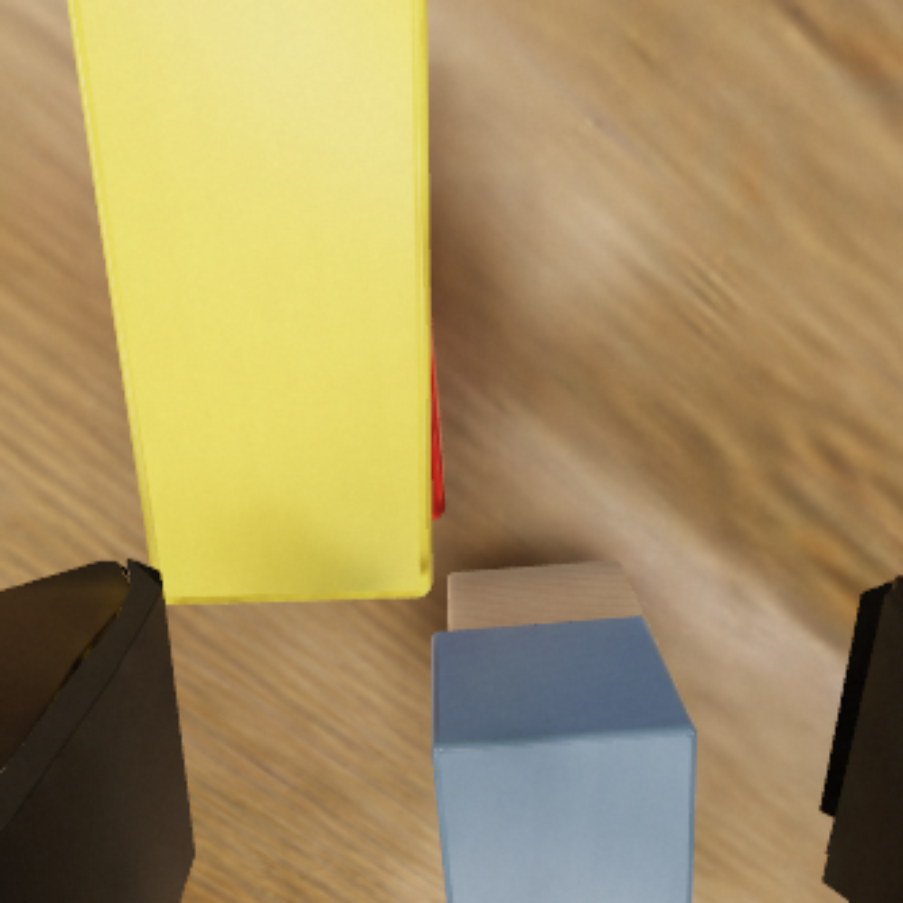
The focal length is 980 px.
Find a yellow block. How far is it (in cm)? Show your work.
Pixel: (296, 115)
Endpoints: (105, 271), (427, 268)
Apparent span = sqrt((427 - 105)^2 + (271 - 268)^2) = 322 px
True span: about 2.9 cm
Depth = focal length * true span / apparent span = 980 * 2.9 / 322 = 8.8 cm
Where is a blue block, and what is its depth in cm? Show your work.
Pixel: (540, 869)
Endpoints: (442, 850), (694, 850)
Apparent span = 694 - 442 = 252 px
True span: about 3.0 cm
Depth = focal length * true span / apparent span = 980 * 3.0 / 252 = 11.7 cm
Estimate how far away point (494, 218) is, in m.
0.14
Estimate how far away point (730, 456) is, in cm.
15.7
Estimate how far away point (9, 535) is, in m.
0.16
